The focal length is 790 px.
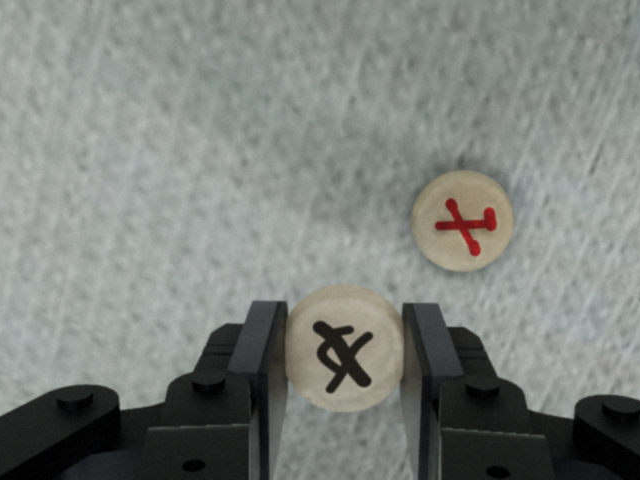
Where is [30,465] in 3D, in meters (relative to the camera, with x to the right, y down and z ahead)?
(-0.035, 0.028, 0.097)

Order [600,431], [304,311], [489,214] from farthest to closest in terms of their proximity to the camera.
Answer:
[489,214]
[304,311]
[600,431]

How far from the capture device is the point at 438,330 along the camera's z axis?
141 millimetres

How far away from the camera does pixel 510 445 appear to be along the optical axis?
3.56 inches

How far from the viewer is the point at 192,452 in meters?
0.089

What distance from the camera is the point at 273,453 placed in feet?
0.440

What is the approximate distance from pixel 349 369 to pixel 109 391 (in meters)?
0.055

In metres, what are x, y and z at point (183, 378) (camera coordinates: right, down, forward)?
(-0.020, 0.021, 0.119)

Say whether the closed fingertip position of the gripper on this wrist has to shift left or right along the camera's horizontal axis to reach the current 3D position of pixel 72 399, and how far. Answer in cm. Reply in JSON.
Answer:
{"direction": "left", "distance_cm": 3.9}

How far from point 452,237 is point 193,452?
0.120 metres

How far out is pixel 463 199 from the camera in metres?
0.194

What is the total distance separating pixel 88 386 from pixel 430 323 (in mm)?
61

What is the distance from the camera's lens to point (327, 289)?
6.14 inches

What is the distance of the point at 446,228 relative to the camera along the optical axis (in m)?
0.196

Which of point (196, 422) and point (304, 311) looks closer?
point (196, 422)

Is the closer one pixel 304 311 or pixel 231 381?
pixel 231 381

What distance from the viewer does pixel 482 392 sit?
4.42 inches

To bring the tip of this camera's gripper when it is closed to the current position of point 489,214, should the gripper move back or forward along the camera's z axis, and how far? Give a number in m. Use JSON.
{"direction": "forward", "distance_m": 0.040}

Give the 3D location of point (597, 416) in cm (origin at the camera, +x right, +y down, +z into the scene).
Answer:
(3.8, 2.4, 10.8)

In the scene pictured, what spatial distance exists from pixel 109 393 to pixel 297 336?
0.048 metres

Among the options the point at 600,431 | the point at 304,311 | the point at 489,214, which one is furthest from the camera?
the point at 489,214

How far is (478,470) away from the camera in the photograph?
0.280 ft

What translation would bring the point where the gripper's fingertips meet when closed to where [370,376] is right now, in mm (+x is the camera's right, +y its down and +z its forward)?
(5, 3, 1)

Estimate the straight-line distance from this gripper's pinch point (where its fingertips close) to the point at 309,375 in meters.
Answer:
0.008

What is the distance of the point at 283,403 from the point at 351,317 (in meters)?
0.021

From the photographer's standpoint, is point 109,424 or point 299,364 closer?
point 109,424
